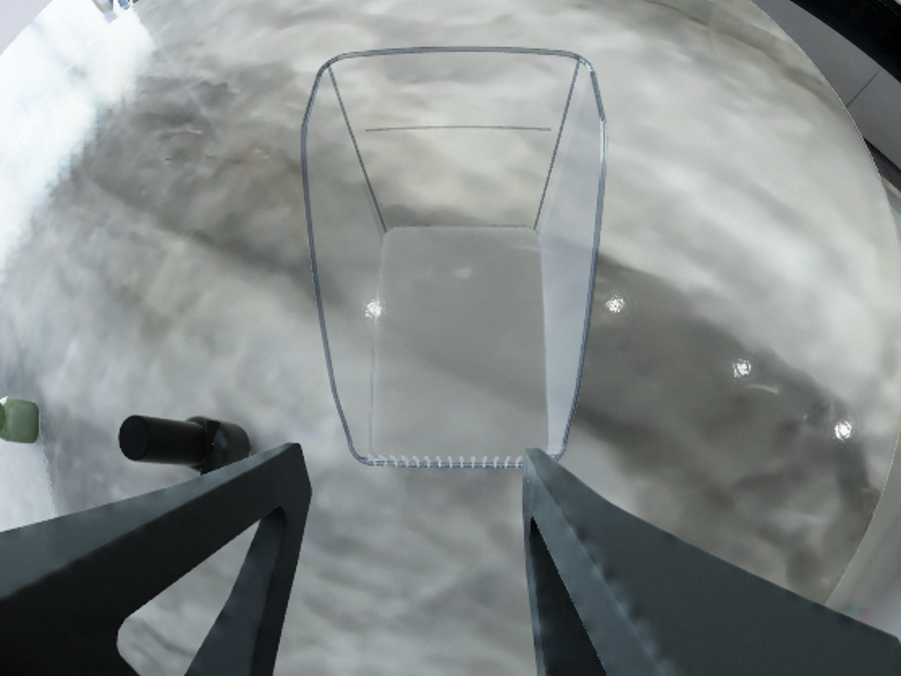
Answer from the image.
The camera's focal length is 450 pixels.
Prompt: Where is the clear plastic container @ (406, 198) relative to my fingertips, in my own frame?
A) 2.1 cm to the right, 4.7 cm down and 14.9 cm forward
B) 2.1 cm to the right, 4.7 cm up and 14.9 cm forward
C) 2.1 cm to the left, 4.7 cm down and 14.9 cm forward
D) 2.1 cm to the left, 4.7 cm up and 14.9 cm forward
Response: D)

Prompt: The small green bottle @ (25, 409) is on the left or the right of the end effector?
A) right
B) left
Response: B)

Prompt: Estimate how much forward motion is left before the fingertips come level with the small green bottle @ (25, 409).
A) 14.0 cm
B) 5.7 cm
C) 3.7 cm
D) 9.0 cm
Response: D)

Prompt: Is point (198, 452) within a radius of 8 cm around the gripper fingertips?
A) Yes
B) No
Response: B)

Prompt: is the gripper right of point (245, 450)
A) No
B) Yes
Response: B)

